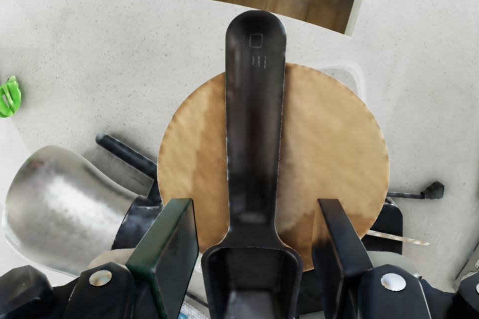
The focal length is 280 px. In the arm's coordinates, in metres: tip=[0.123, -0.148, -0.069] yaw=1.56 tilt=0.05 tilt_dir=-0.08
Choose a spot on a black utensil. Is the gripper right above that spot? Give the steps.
Black utensil: pixel (254, 64)
Going straight down, the gripper lands at: (256, 188)
Gap right in the picture ≈ -0.001 m
Gap up in the picture ≈ 0.050 m
Picture right, in the arm's axes = (cos(yaw), sin(yaw)) = (cos(1.56), sin(1.56)) = (0.011, 1.000)
Picture up, in the arm's axes = (-sin(yaw), cos(yaw)) = (-1.000, 0.011)
Move = gap right × picture right + gap up × picture up = -0.001 × (0.011, 1.000) + 0.050 × (-1.000, 0.011) = (-0.050, 0.000) m
Target = tip + move = (0.123, -0.148) + (-0.050, 0.000) = (0.073, -0.148) m
Length of the move = √((-0.050)² + 0.000²) = 0.050 m
Lined up (within 0.02 m)? 0.050 ≥ 0.02, so no
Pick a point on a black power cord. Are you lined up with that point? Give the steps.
Black power cord: pixel (431, 194)
Going straight down, the gripper lands at: (256, 188)
Gap right in the picture ≈ 0.228 m
Gap up in the picture ≈ -0.104 m
Picture right, in the arm's axes = (cos(yaw), sin(yaw)) = (cos(1.56), sin(1.56)) = (0.011, 1.000)
Picture up, in the arm's axes = (-sin(yaw), cos(yaw)) = (-1.000, 0.011)
Move = gap right × picture right + gap up × picture up = 0.228 × (0.011, 1.000) + (-0.104) × (-1.000, 0.011) = (0.107, 0.227) m
Target = tip + move = (0.123, -0.148) + (0.107, 0.227) = (0.230, 0.079) m
Length of the move = √(0.107² + 0.227²) = 0.251 m
Lined up (within 0.02 m)? 0.251 ≥ 0.02, so no
